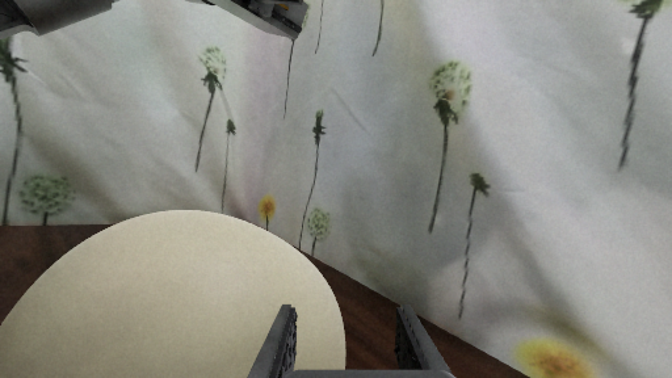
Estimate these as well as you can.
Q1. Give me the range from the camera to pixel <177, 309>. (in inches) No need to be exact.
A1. Around 6 in.

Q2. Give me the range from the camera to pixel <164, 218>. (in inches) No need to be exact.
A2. Around 8 in.

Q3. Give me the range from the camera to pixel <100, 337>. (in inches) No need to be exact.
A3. Around 5 in.

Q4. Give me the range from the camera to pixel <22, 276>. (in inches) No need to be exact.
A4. Around 14 in.

